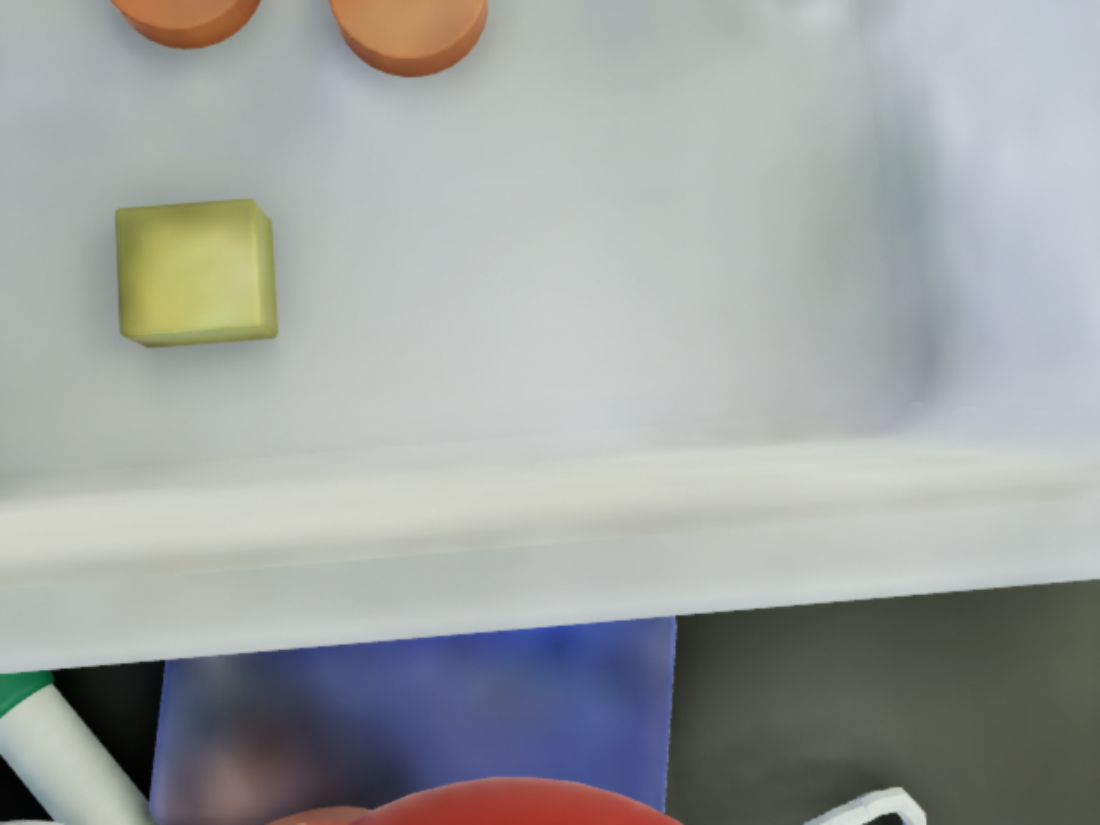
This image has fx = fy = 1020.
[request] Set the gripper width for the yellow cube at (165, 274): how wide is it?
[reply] Around 0.033 meters across.
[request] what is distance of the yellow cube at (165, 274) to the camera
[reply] The camera is 0.217 meters from the yellow cube at (165, 274).
